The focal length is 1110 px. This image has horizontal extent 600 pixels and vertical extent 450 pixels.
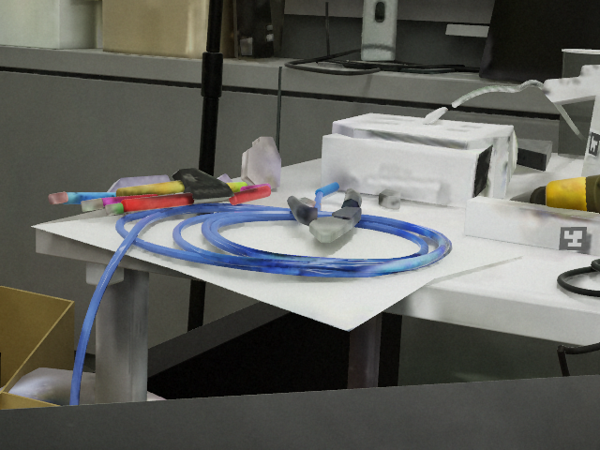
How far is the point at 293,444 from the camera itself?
384mm

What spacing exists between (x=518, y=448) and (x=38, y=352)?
99.6cm

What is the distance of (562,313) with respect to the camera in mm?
683

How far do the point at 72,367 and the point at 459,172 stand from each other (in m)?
0.722

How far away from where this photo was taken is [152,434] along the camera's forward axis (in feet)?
1.272

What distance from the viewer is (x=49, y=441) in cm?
37.8

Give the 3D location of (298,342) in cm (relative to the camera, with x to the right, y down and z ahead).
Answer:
(-0.2, 17.6, 166.7)

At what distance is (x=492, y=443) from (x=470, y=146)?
649mm

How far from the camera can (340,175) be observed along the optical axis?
1.069 m

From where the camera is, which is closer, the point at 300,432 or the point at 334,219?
the point at 300,432

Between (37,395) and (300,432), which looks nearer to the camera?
(300,432)

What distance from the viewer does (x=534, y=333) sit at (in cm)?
69.3

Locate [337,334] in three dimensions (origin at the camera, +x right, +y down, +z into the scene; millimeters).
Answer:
(60, 176, 1788)

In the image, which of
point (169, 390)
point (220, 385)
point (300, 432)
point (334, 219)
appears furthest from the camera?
point (220, 385)

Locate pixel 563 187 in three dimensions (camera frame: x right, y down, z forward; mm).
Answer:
(206, -29, 868)

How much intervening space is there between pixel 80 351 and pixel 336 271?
0.606 ft

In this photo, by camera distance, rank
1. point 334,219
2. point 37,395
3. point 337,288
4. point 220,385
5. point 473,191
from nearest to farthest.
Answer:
point 337,288, point 334,219, point 473,191, point 37,395, point 220,385

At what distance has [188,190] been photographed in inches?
35.62

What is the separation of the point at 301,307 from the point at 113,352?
273 mm

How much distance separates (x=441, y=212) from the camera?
3.246ft

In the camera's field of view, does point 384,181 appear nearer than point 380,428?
No

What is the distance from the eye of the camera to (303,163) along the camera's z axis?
126.0 cm

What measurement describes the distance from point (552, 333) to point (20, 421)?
0.389m
